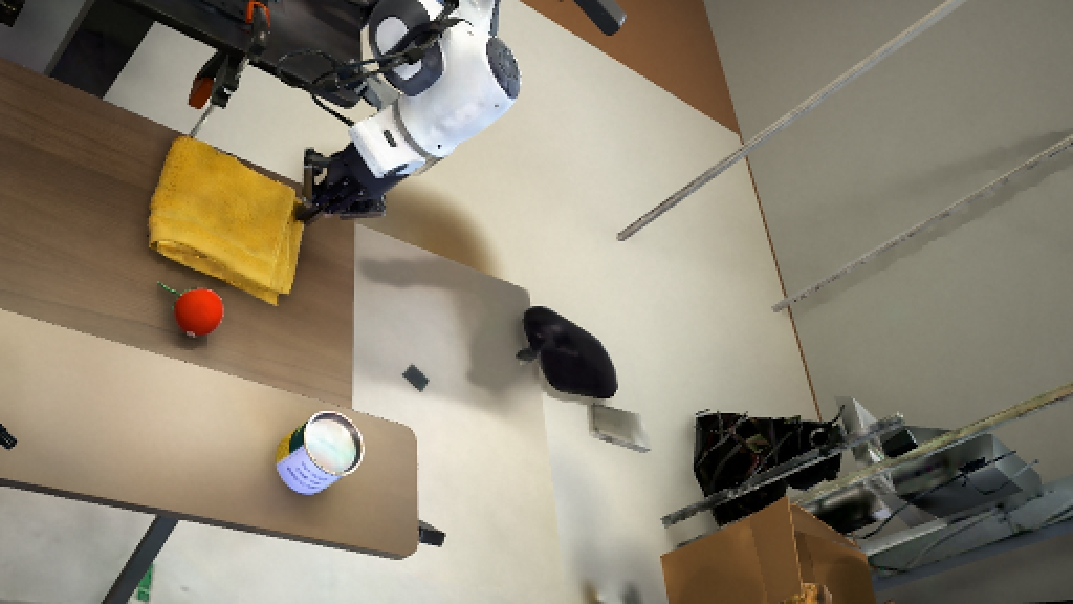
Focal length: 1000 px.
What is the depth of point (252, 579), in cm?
180.0
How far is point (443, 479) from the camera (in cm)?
221.6
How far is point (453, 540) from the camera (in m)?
2.155
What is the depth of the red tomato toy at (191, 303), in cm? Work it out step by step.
Real size ~ 4.6 cm
Opposite edges: (174, 312), (213, 293)
Apparent size = sqrt((213 - 174)**2 + (312 - 293)**2) = 43 px
Distance = focal length * real size / apparent size = 1000 * 4.6 / 43 = 107.0 cm
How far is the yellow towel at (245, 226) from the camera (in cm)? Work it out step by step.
Real size ~ 18.8 cm
Opposite edges: (156, 186), (299, 250)
Apparent size = sqrt((299 - 156)**2 + (250 - 186)**2) = 157 px
Distance = focal length * real size / apparent size = 1000 * 18.8 / 157 = 119.7 cm
